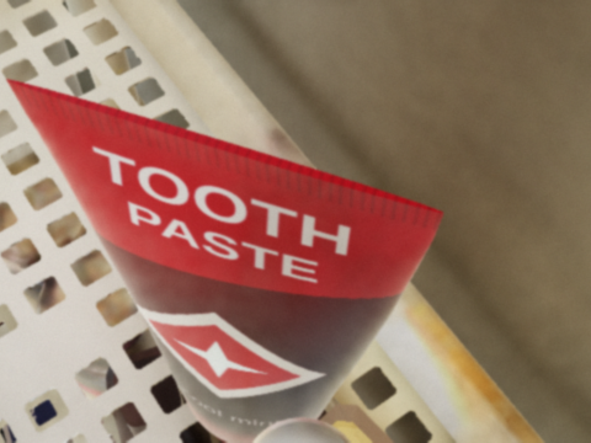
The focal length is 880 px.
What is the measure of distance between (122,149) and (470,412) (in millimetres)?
131

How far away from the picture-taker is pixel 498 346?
0.230 metres

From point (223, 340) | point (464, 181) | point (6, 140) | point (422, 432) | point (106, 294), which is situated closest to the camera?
point (223, 340)

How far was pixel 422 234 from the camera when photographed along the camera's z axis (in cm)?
9.9

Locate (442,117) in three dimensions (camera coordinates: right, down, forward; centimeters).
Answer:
(3.2, -2.3, 19.2)

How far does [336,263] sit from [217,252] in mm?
17

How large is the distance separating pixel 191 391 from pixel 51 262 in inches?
3.16

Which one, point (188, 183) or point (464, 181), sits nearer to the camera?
point (188, 183)

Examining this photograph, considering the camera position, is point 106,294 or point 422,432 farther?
point 422,432

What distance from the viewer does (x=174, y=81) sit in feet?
0.865

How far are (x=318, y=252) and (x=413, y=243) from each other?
1.3 cm

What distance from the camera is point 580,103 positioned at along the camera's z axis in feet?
0.489

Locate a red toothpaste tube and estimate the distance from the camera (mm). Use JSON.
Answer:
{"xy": [237, 292], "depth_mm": 125}

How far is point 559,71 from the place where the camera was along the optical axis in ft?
0.490

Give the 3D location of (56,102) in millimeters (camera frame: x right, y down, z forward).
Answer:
(-28, -14, 101)

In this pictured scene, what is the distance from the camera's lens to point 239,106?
0.788 feet

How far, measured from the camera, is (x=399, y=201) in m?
0.094

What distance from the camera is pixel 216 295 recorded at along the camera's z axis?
0.421ft
